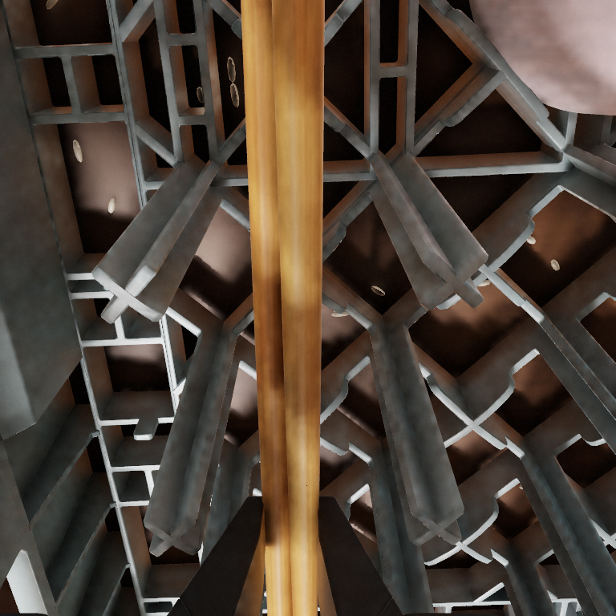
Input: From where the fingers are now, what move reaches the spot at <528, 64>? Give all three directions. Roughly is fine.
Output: right: 5 centimetres, up: 10 centimetres, forward: 4 centimetres
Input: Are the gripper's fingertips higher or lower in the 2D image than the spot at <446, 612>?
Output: higher
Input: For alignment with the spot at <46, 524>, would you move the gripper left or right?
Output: left
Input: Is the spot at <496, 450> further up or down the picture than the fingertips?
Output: up
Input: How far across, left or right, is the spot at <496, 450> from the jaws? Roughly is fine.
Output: right: 8 centimetres
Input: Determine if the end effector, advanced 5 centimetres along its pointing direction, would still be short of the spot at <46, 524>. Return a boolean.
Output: false
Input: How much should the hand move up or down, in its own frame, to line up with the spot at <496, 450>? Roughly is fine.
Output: down: 4 centimetres
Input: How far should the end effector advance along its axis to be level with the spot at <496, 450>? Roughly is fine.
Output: 8 centimetres
